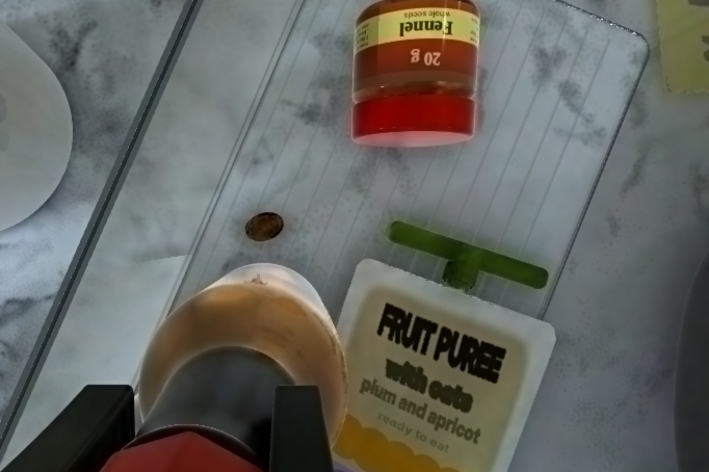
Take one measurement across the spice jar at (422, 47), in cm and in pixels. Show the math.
Actual span ≈ 4.4 cm
Edges: (353, 47), (478, 47)
Span in pixels = 478 - 353 = 125 px
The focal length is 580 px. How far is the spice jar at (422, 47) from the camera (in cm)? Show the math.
Distance from the camera = focal length * actual span / span in pixels = 580 * 4.4 / 125 = 20.4 cm
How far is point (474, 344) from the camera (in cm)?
22.2
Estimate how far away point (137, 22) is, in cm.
24.8
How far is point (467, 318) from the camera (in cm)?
22.5
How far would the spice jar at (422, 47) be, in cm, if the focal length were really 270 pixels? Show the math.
Distance from the camera = focal length * actual span / span in pixels = 270 * 4.4 / 125 = 9.5 cm
